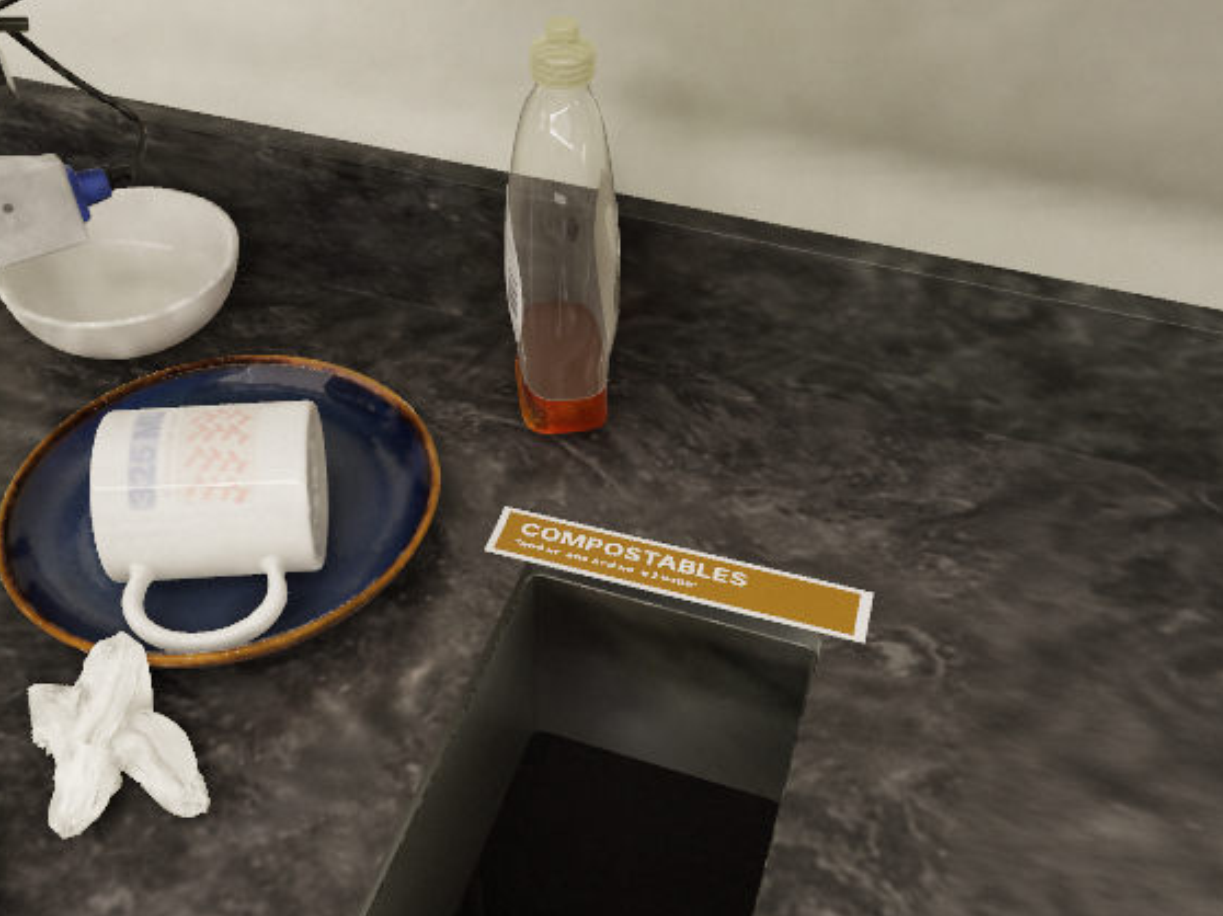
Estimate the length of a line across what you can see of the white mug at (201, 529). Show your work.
True size ≈ 11.3 cm
Edges: (94, 535), (328, 522)
Size in the image = √((328 − 94)² + (535 − 522)²) = 234 px
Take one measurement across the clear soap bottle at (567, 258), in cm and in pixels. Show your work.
True size ≈ 6.0 cm
Edges: (504, 258), (619, 258)
Size in the image = 619 − 504 = 115 px
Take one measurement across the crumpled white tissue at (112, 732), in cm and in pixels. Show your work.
True size ≈ 5.7 cm
Edges: (39, 746), (172, 721)
Size in the image = √((172 − 39)² + (746 − 721)²) = 135 px
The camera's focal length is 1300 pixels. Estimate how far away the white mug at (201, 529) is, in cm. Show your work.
Depth = focal length × true size ÷ size in the image = 1300 × 11.3 ÷ 234 = 62.8 cm
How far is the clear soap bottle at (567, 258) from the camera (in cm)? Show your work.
Depth = focal length × true size ÷ size in the image = 1300 × 6.0 ÷ 115 = 67.8 cm
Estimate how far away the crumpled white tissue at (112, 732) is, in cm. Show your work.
Depth = focal length × true size ÷ size in the image = 1300 × 5.7 ÷ 135 = 54.9 cm
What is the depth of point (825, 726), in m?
0.58
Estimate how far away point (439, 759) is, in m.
0.58
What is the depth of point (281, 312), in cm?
80.1
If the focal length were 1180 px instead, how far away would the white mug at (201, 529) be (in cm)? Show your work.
Depth = focal length × true size ÷ size in the image = 1180 × 11.3 ÷ 234 = 57.0 cm
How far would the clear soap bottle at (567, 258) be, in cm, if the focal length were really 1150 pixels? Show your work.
Depth = focal length × true size ÷ size in the image = 1150 × 6.0 ÷ 115 = 60.0 cm
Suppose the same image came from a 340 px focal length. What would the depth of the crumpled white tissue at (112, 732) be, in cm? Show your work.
Depth = focal length × true size ÷ size in the image = 340 × 5.7 ÷ 135 = 14.4 cm
